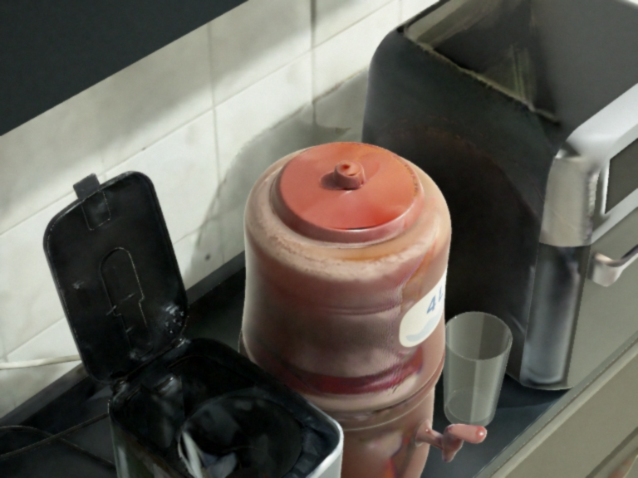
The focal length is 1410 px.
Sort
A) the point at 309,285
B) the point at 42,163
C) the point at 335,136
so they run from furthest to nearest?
the point at 335,136, the point at 42,163, the point at 309,285

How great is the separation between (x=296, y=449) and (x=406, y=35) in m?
0.497

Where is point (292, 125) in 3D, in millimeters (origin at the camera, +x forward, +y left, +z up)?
(1725, 32, 138)

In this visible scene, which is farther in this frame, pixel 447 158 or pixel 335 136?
pixel 335 136

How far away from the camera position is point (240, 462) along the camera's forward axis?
1.351 meters

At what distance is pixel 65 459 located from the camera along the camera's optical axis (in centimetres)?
157.5

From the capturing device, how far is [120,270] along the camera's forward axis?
1279 millimetres

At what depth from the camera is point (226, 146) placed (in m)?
1.645

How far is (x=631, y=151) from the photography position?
4.757 ft

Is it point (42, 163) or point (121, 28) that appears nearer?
point (121, 28)

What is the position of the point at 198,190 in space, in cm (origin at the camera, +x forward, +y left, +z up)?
(164.5, 14.1, 5.7)

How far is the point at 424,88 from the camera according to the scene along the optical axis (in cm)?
150.5

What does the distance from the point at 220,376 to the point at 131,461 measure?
124 millimetres

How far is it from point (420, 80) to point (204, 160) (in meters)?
0.279

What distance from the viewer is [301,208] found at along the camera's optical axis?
1.280 metres

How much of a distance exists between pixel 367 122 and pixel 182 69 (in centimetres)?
22.4

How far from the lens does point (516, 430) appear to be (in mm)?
1608
